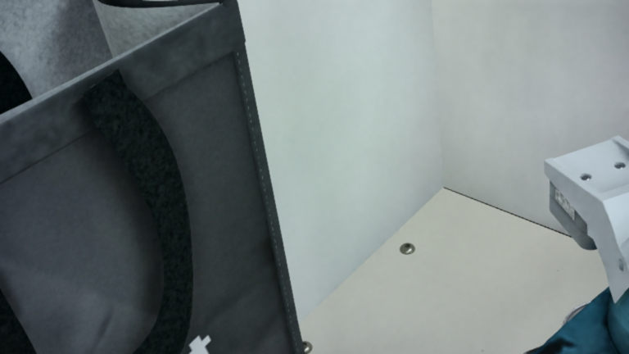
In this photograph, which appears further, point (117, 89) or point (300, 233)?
point (300, 233)

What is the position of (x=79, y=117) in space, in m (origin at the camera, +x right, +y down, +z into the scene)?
(-0.110, -0.028, 0.561)

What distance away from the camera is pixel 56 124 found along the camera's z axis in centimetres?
55.4

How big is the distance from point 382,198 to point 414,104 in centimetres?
8.5

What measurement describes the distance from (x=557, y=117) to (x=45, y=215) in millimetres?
514

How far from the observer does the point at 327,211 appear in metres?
0.965

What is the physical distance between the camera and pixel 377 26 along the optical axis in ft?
3.079

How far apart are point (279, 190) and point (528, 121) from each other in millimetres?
226

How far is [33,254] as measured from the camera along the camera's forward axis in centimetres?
57.5

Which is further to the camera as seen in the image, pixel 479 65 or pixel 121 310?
pixel 479 65

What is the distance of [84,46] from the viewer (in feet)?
2.268

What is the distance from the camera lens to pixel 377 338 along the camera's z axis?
0.962 metres

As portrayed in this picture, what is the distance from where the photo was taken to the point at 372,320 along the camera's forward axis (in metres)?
0.978

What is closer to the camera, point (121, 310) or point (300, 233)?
point (121, 310)

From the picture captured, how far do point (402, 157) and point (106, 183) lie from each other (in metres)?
0.474

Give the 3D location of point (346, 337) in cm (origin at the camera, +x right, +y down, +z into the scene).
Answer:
(2.5, 12.8, 96.7)

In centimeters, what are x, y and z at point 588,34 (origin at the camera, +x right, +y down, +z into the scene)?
(20.5, -10.6, 90.1)

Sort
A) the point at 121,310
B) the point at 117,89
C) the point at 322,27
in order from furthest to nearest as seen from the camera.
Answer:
the point at 322,27, the point at 121,310, the point at 117,89

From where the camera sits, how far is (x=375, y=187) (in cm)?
101.1

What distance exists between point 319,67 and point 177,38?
1.050 ft

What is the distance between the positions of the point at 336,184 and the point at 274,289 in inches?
9.63

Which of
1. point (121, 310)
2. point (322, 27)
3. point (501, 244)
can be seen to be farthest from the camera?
point (501, 244)

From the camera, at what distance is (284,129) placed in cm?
88.6
